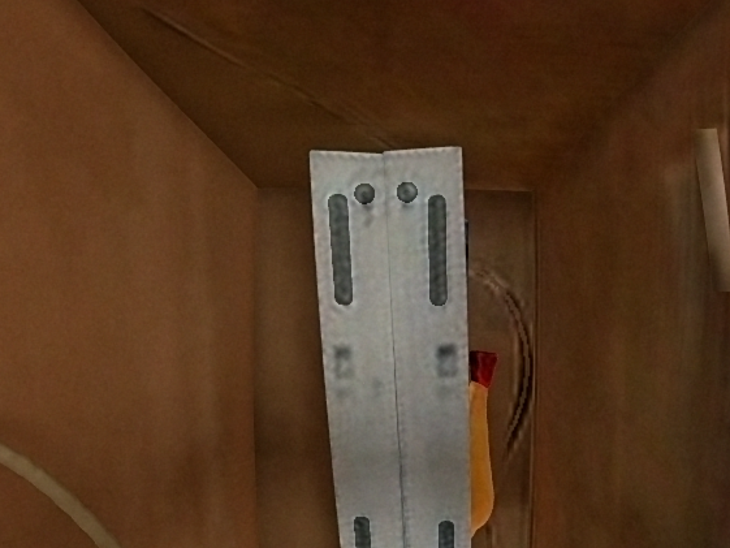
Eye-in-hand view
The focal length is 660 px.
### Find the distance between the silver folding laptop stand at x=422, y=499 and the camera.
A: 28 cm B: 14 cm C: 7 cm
A

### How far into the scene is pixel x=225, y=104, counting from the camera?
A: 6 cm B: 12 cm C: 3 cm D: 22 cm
D

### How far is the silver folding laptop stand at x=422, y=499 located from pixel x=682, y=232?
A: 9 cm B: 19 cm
B

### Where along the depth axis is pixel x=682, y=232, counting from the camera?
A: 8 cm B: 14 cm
B

